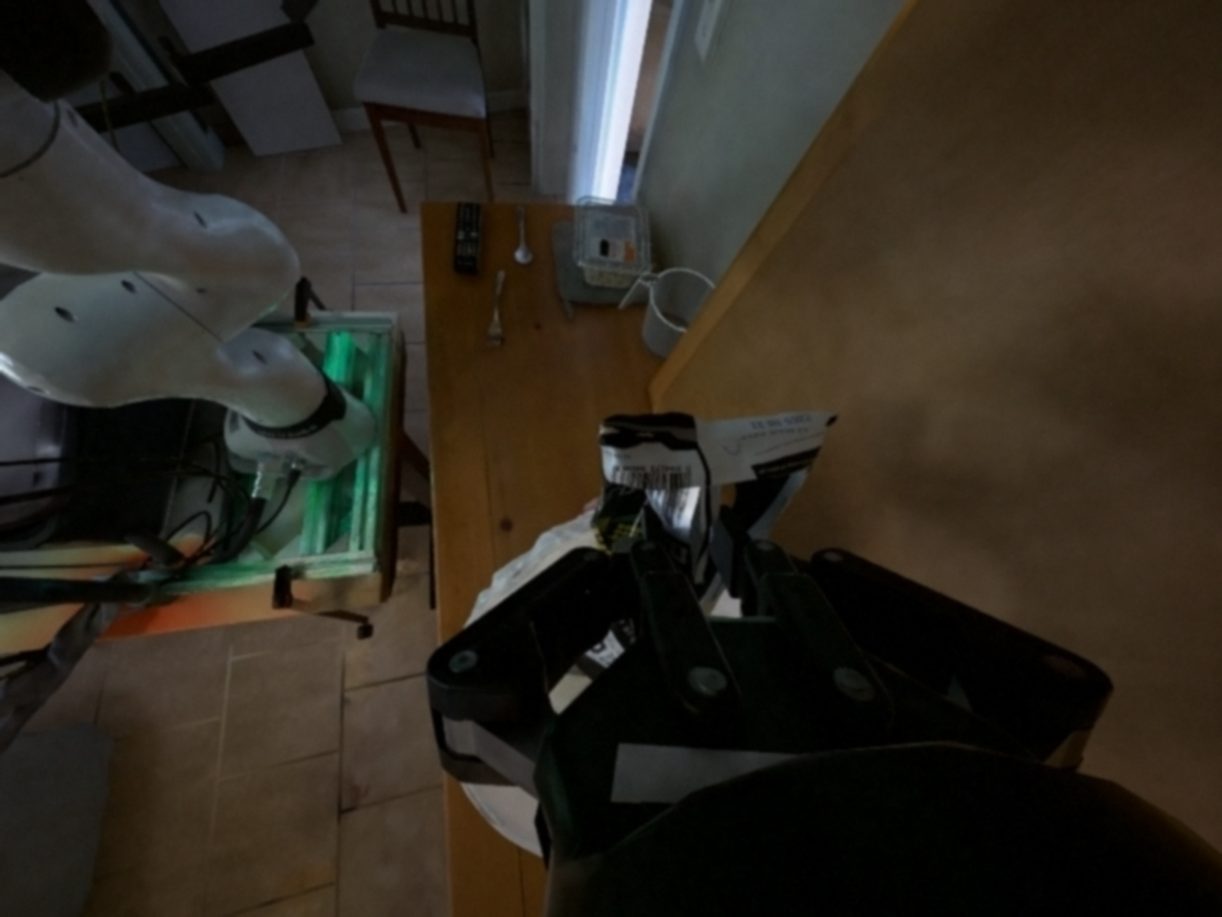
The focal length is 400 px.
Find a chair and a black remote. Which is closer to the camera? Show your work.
Chair: pixel (463, 104), depth ≈ 149.8 cm
Black remote: pixel (471, 261), depth ≈ 74.7 cm
Depths: 74.7 < 149.8
Closer: black remote
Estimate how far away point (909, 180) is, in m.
0.28
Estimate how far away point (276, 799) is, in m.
1.12
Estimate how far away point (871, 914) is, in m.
0.03
